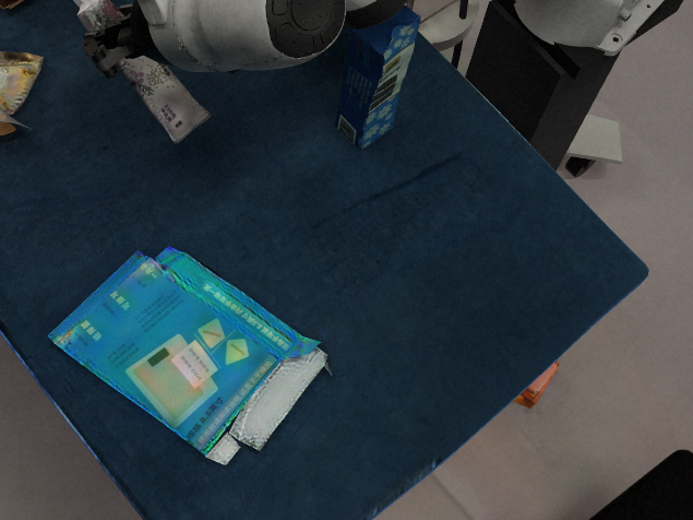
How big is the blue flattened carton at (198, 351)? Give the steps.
True size ≈ 23.6 cm
Opposite edges: (104, 282), (285, 416)
Size in pixels = √((285 − 104)² + (416 − 282)²) = 225 px
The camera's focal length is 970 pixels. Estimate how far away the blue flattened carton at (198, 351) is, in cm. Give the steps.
Depth = focal length × true size ÷ size in pixels = 970 × 23.6 ÷ 225 = 101.7 cm
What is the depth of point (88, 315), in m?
0.98
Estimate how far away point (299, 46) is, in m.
0.73
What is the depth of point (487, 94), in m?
1.39
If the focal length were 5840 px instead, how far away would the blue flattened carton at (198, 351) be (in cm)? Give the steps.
Depth = focal length × true size ÷ size in pixels = 5840 × 23.6 ÷ 225 = 612.6 cm
